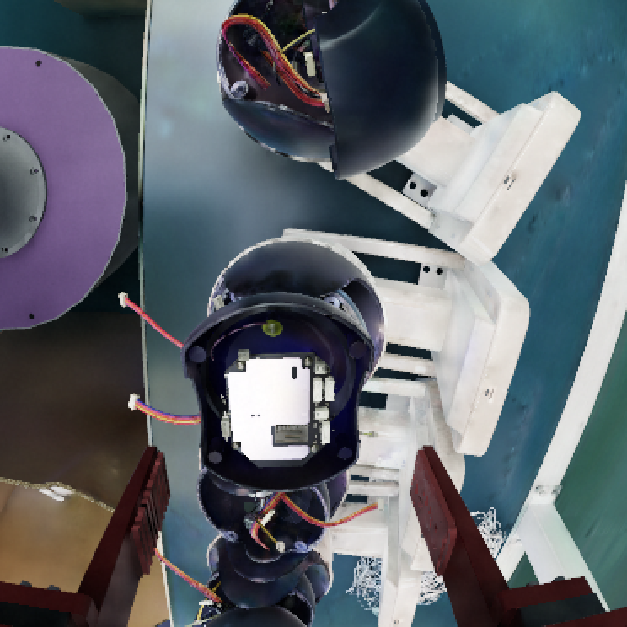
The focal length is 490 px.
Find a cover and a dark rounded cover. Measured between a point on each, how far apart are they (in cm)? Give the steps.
Cover: pixel (375, 107), depth ≈ 14.0 cm
Dark rounded cover: pixel (280, 423), depth ≈ 24.1 cm
Offset in the image plane ≈ 11.6 cm
Depth offset = 24.1 − 14.0 = 10.1 cm
Straight-line distance = √(offset in the image plane² + depth offset²) = √(11.6² + 10.1²) = 15.4 cm
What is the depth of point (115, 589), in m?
0.117
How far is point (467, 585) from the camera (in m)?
0.119
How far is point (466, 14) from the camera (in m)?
0.287
